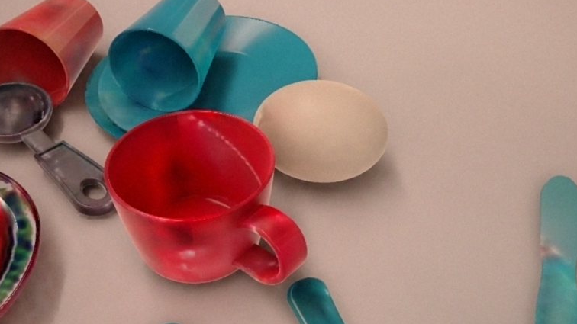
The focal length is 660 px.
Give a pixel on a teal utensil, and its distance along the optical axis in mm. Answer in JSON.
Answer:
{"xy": [315, 321], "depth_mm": 223}

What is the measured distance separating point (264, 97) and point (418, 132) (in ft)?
0.241

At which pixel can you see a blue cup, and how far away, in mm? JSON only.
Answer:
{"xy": [175, 56], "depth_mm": 326}

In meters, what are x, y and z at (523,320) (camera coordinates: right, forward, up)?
(0.082, 0.226, -0.055)

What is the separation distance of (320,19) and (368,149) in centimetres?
14.6

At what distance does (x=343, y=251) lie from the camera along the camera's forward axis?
0.250m

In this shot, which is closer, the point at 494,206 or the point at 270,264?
the point at 270,264

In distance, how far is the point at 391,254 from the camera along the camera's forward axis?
0.816ft

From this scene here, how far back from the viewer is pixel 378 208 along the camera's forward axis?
0.266m

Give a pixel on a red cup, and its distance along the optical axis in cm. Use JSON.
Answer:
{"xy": [43, 59], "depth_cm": 33.9}

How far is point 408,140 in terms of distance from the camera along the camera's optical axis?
0.297m

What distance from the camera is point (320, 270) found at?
0.799 feet

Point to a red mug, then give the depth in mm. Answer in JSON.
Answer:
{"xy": [169, 181], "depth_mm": 259}

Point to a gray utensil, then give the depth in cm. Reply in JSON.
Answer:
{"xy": [27, 104], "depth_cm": 31.0}

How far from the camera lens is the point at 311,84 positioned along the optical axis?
25.9 cm

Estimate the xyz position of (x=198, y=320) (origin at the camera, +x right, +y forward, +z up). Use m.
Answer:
(-0.031, 0.228, -0.055)

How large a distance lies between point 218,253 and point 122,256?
0.158ft

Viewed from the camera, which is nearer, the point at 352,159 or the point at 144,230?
the point at 144,230

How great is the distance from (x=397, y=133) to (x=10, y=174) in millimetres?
170

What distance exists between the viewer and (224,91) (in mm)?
314

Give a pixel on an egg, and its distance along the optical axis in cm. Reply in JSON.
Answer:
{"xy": [328, 123], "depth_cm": 24.9}

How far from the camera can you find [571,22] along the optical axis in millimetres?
373
